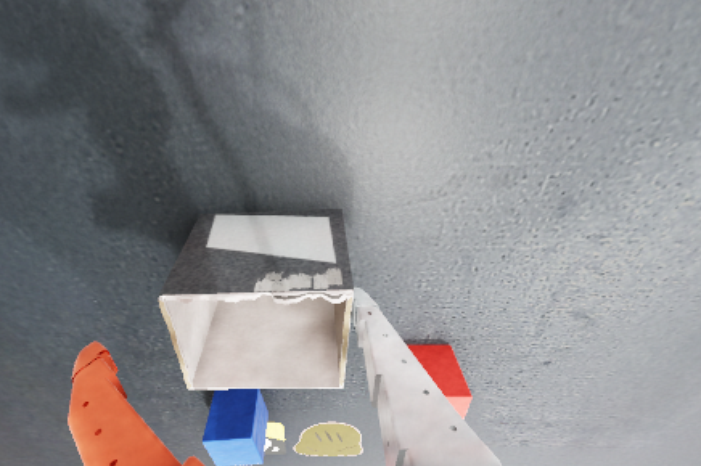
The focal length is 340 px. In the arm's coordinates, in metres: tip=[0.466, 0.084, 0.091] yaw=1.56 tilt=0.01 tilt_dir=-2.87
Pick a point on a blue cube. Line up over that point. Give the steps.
Blue cube: at (248, 410)
Spot straight below the gripper: (312, 251)
Error right in the picture: about -0.037 m
Error up in the picture: about -0.107 m
Picture right, in the arm's axes = (cos(yaw), sin(yaw)) = (cos(1.56), sin(1.56)) = (0.011, 1.000)
Picture up, in the arm's axes = (-sin(yaw), cos(yaw)) = (-1.000, 0.011)
Move = error right * picture right + error up * picture up = -0.037 * (0.011, 1.000) + (-0.107) * (-1.000, 0.011) = (0.107, -0.038) m
New position = tip + move = (0.466, 0.084) + (0.107, -0.038) = (0.573, 0.046) m
Length of the move = sqrt(0.107^2 + (-0.038)^2) = 0.114 m
Lined up before moving (within 0.02 m)? 0.114 >= 0.02, so no
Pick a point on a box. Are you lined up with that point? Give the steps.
Box: at (227, 323)
Spot straight below the gripper: (312, 251)
Error right in the picture: about -0.039 m
Error up in the picture: about -0.027 m
Picture right, in the arm's axes = (cos(yaw), sin(yaw)) = (cos(1.56), sin(1.56)) = (0.011, 1.000)
Picture up, in the arm's axes = (-sin(yaw), cos(yaw)) = (-1.000, 0.011)
Move = error right * picture right + error up * picture up = -0.039 * (0.011, 1.000) + (-0.027) * (-1.000, 0.011) = (0.027, -0.039) m
New position = tip + move = (0.466, 0.084) + (0.027, -0.039) = (0.493, 0.045) m
Length of the move = sqrt(0.027^2 + (-0.039)^2) = 0.047 m
Lined up (within 0.02 m)? 0.047 >= 0.02, so no
